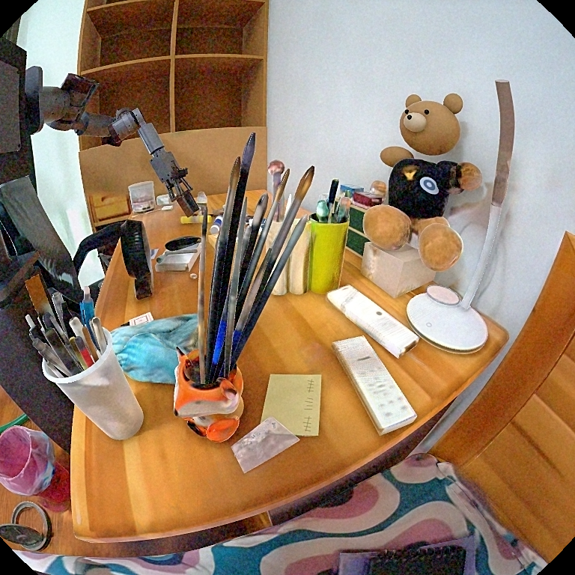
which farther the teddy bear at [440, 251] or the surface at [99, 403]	the teddy bear at [440, 251]
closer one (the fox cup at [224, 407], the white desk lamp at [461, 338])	the fox cup
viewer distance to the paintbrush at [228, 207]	0.172 m
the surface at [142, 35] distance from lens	0.809 m
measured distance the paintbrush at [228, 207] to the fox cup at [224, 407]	0.153 m
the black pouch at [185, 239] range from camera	0.552 m
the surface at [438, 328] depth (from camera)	0.340 m
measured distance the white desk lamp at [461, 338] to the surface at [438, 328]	0.040 m
